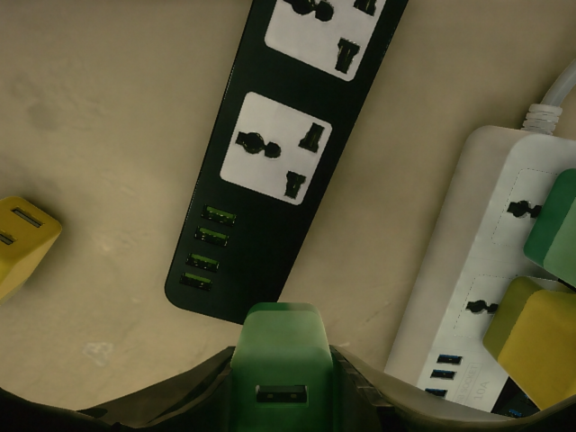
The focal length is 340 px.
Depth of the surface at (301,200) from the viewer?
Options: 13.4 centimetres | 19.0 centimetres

13.4 centimetres

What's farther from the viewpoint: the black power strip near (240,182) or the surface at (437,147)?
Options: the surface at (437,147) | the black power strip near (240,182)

the surface at (437,147)

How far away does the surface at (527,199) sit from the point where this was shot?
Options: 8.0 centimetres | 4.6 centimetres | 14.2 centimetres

14.2 centimetres

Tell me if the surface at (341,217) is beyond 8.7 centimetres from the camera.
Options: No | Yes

Yes

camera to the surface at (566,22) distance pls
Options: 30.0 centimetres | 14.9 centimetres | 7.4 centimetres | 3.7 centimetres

14.9 centimetres

